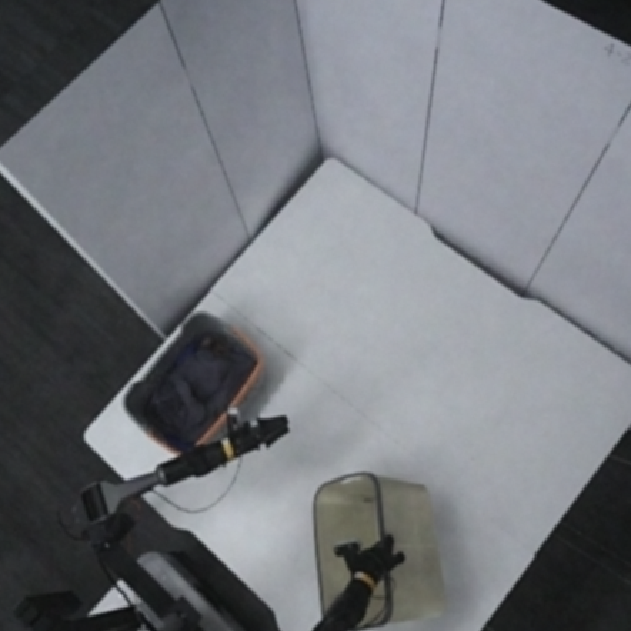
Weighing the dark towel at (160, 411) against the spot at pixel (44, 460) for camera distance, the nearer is the dark towel at (160, 411).
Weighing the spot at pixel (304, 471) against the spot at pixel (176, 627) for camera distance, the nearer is the spot at pixel (176, 627).
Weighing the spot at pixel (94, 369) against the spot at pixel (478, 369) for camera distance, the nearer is the spot at pixel (478, 369).
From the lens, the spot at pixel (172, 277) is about 2.27 m away.
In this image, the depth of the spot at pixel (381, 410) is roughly 2.35 m.
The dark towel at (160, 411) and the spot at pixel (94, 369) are 1.00 m apart.
